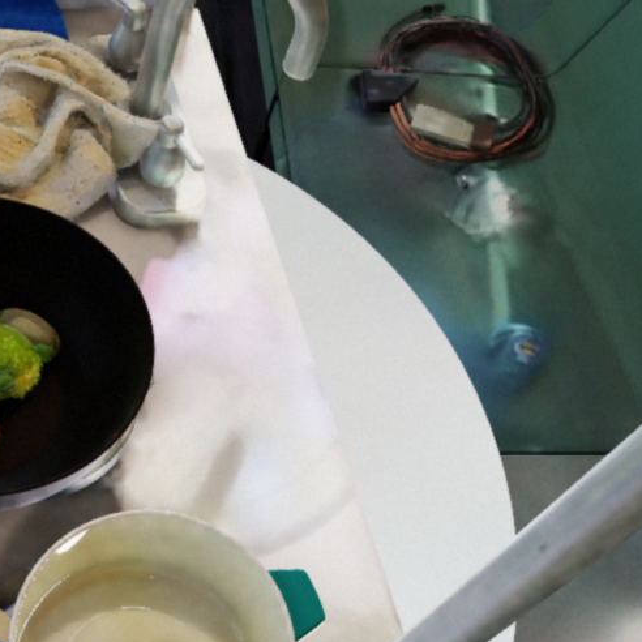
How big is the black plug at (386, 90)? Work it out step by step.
True size ≈ 9.4 cm
Opposite edges: (361, 90), (413, 90)
Size in the image = 413 − 361 = 52 px
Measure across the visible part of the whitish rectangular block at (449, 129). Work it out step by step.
True size ≈ 13.8 cm
Opposite edges: (412, 119), (491, 141)
Size in the image = √((491 − 412)² + (141 − 119)²) = 82 px
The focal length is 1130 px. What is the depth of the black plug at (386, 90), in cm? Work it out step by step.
Depth = focal length × true size / size in the image = 1130 × 9.4 / 52 = 204.3 cm
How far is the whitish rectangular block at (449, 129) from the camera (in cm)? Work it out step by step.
Depth = focal length × true size / size in the image = 1130 × 13.8 / 82 = 190.2 cm
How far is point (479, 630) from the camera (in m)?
0.452
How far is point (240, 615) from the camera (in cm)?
54.5
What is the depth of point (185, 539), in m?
0.529
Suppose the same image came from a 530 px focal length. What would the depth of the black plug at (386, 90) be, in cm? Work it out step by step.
Depth = focal length × true size / size in the image = 530 × 9.4 / 52 = 95.8 cm
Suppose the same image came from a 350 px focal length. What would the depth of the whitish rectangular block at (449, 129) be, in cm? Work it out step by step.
Depth = focal length × true size / size in the image = 350 × 13.8 / 82 = 58.9 cm
